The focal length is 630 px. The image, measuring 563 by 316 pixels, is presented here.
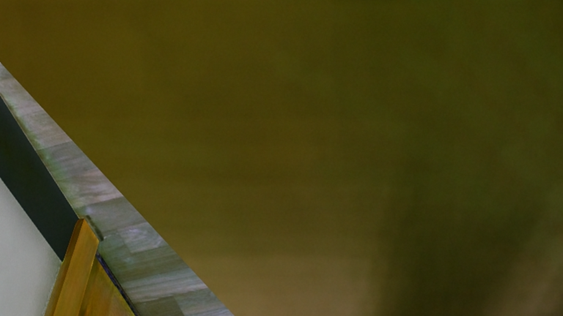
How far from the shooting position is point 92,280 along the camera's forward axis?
1150mm

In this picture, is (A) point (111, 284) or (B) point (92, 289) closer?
(B) point (92, 289)

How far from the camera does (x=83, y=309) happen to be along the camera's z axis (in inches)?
43.06

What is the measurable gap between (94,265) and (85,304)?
0.292 feet

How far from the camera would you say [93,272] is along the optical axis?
1163mm

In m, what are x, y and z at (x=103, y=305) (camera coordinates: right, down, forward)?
(-0.329, 0.273, 1.171)

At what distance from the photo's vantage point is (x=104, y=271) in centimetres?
120.7

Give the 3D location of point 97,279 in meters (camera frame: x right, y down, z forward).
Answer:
(-0.340, 0.226, 1.173)

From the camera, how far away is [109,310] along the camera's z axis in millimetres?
1189

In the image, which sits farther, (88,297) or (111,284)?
(111,284)

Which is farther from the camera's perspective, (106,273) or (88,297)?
(106,273)

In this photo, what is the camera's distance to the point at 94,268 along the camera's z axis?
1169mm

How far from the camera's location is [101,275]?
1.191 m

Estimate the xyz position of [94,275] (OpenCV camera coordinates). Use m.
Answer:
(-0.344, 0.216, 1.163)

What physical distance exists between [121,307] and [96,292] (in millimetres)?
101

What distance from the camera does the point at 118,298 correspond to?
48.75 inches

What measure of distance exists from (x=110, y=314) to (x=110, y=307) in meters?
0.014

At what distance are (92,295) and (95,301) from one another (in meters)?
0.013

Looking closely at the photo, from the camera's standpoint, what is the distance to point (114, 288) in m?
1.232

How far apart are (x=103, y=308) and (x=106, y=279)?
0.060 m

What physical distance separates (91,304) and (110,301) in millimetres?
77
